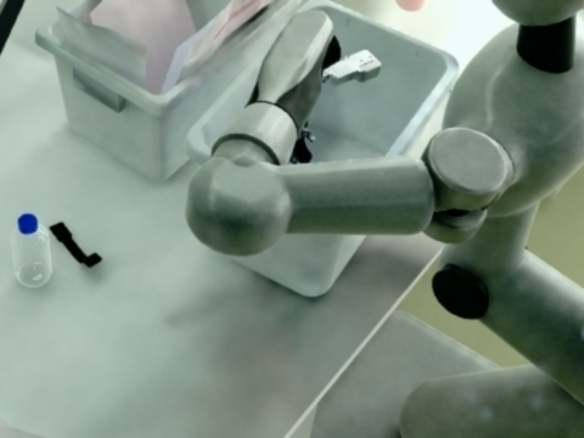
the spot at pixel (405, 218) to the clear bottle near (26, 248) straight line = 2 feet
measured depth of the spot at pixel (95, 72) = 6 feet
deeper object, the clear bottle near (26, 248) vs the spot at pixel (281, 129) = the clear bottle near (26, 248)
